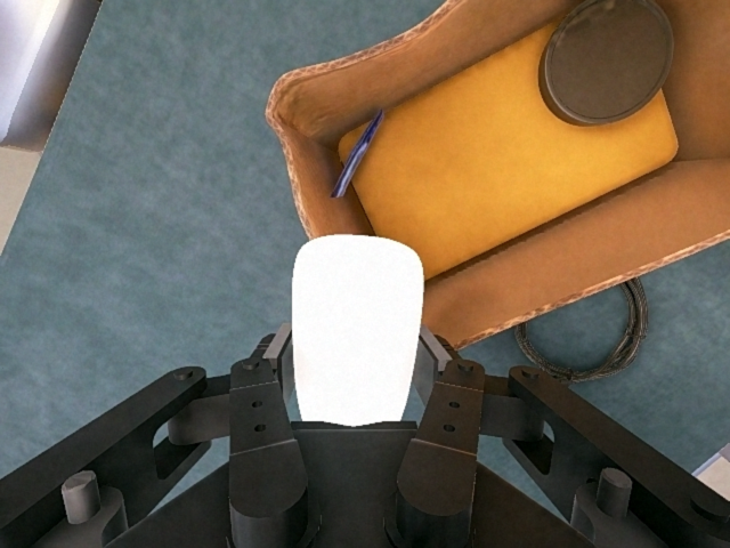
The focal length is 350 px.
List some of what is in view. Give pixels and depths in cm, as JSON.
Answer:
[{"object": "cable", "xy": [565, 377], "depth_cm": 32.3}]

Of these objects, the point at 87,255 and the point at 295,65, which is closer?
the point at 295,65

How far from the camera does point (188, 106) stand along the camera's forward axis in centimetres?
31.6

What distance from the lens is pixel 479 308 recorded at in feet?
0.640

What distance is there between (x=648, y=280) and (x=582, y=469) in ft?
1.010

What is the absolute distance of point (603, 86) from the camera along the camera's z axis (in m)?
0.210

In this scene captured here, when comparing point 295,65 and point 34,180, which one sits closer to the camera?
point 295,65

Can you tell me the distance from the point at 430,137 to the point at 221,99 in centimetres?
19.9

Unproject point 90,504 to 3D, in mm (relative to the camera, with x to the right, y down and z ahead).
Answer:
(-51, 43, 65)

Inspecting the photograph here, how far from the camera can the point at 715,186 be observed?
0.186 m

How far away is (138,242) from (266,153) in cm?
16.3

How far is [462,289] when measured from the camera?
23.3 centimetres

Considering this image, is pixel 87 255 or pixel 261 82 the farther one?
pixel 87 255

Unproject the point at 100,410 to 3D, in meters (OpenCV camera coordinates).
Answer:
(-0.308, 0.159, 0.405)

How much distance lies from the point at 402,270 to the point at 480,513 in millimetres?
72

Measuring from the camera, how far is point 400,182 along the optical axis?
0.248 m

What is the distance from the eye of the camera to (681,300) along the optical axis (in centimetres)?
30.9

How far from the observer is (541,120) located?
230 mm
